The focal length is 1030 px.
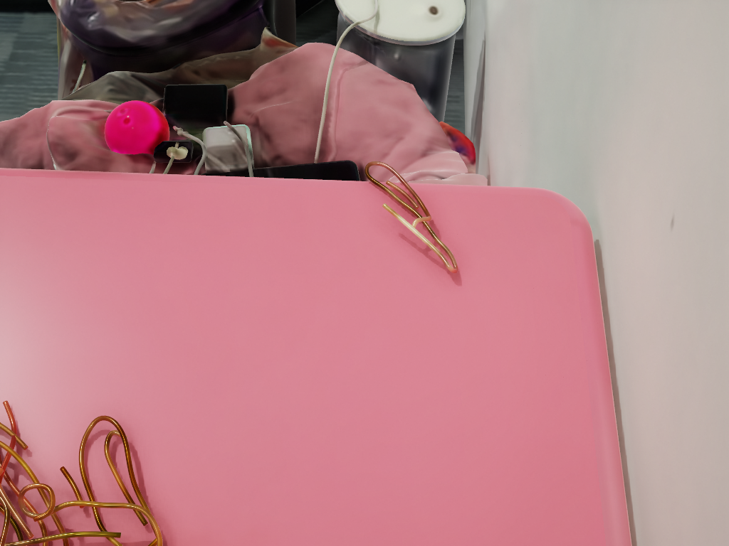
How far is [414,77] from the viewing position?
1.059m

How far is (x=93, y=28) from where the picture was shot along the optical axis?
3.298ft

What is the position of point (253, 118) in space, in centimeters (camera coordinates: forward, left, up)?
(90.6, 9.8, 13.6)

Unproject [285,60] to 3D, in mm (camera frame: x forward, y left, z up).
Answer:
(964, 73, 199)

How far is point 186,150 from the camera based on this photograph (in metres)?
0.867

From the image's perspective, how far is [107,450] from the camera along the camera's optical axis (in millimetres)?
362

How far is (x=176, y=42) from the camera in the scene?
41.28 inches

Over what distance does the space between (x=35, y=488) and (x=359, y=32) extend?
30.40 inches

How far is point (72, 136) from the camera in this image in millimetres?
845

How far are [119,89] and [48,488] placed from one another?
68.1cm

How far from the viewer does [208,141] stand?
87.7cm

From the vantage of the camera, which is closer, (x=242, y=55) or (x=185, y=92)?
(x=185, y=92)

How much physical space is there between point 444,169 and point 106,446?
1.722ft

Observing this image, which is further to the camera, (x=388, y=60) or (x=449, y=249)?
(x=388, y=60)

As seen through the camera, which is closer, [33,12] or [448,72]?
[448,72]

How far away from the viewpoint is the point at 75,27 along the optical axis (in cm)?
100.8

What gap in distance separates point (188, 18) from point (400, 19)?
0.697 feet
